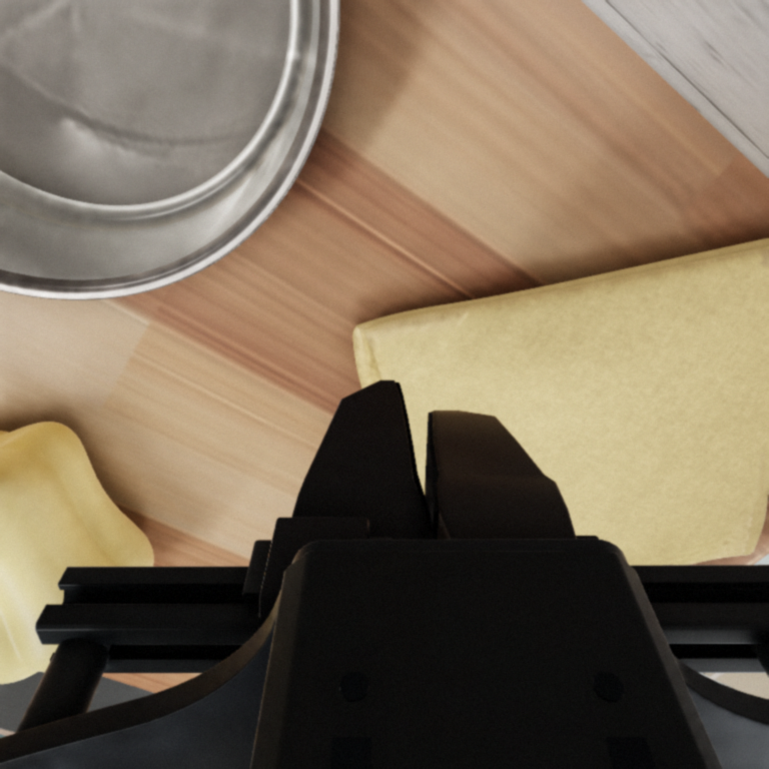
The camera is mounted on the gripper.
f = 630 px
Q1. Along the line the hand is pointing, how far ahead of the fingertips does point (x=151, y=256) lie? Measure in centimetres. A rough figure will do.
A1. 2 centimetres from the fingertips.

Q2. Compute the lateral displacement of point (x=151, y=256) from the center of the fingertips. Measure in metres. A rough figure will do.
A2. My estimate is 0.05 metres to the left.

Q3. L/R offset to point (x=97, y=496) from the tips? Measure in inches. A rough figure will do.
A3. About 3 inches to the left, I think.

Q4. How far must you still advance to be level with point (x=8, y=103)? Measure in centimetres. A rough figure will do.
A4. Approximately 4 centimetres.

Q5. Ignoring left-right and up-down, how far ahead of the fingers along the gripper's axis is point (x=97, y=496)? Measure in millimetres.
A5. 24 millimetres.

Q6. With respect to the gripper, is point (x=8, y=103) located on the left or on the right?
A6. For point (x=8, y=103), it's left.

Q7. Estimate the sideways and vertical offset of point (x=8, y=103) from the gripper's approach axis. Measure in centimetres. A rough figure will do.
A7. Go 8 centimetres to the left and 6 centimetres up.

